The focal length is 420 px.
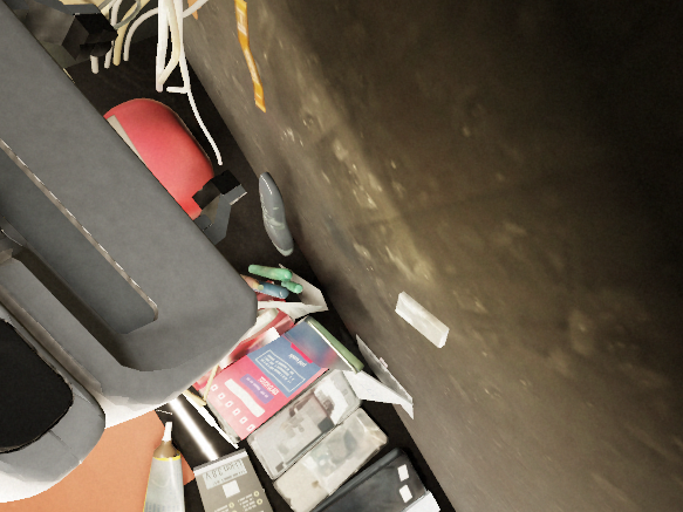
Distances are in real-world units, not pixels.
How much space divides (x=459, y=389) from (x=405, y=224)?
19.0 cm

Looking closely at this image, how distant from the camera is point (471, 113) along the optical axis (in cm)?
20.2

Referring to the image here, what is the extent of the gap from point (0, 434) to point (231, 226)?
1.794 ft

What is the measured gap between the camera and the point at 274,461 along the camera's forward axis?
627 mm

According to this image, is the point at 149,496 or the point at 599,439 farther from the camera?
the point at 149,496

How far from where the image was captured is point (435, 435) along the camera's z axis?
580 mm

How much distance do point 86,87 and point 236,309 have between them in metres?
0.56

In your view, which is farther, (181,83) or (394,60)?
(181,83)

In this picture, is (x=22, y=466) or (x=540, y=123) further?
(x=540, y=123)

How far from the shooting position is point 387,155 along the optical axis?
0.29 meters

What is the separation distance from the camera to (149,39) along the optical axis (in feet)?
1.97

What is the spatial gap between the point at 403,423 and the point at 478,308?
47.8 cm

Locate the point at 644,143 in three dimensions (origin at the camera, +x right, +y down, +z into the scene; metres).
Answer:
(0.104, -0.039, 0.141)

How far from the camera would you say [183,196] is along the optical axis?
1.479 ft

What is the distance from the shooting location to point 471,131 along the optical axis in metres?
0.21

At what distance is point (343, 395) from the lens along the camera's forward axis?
664mm

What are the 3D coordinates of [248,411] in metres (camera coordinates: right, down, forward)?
(-0.127, 0.215, 0.595)
